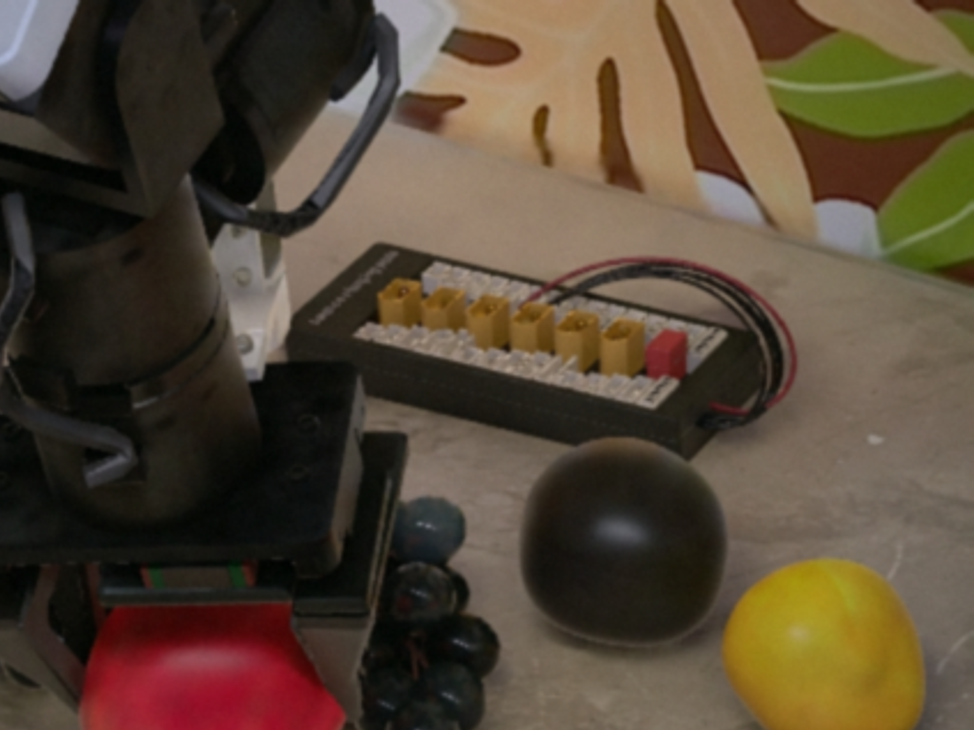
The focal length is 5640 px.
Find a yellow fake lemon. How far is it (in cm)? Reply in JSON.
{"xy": [846, 662], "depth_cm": 153.7}
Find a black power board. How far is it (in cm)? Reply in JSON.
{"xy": [535, 365], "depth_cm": 172.9}
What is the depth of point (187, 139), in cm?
136.6
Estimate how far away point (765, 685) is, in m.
1.54
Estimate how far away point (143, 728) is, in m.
1.50
